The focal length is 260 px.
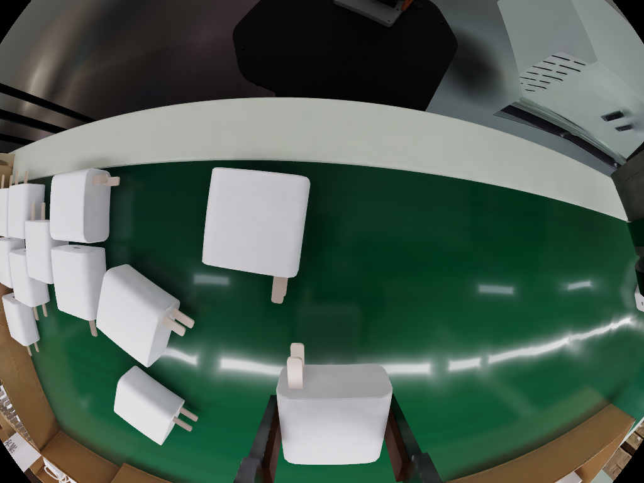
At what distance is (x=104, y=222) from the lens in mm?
142

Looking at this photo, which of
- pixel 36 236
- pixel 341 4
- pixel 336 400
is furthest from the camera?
pixel 341 4

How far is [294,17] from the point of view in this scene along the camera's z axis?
1.574 feet

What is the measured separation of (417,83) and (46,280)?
0.707m

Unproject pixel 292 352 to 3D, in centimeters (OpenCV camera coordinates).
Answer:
(-1.4, 5.1, 11.1)

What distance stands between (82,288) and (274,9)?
0.723 meters

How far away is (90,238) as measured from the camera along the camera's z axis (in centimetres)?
12.8

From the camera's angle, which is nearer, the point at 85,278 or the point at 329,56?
the point at 85,278

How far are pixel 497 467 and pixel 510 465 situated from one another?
0.068 feet

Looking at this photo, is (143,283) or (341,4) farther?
(341,4)

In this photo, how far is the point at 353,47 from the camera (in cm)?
49.1

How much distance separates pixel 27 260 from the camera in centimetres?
12.1

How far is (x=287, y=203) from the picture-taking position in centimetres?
12.0

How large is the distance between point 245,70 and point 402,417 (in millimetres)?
655

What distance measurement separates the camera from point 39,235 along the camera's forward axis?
119 mm

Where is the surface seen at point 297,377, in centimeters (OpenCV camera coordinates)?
(-1.0, 5.7, 9.9)

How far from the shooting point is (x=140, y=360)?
0.128 m
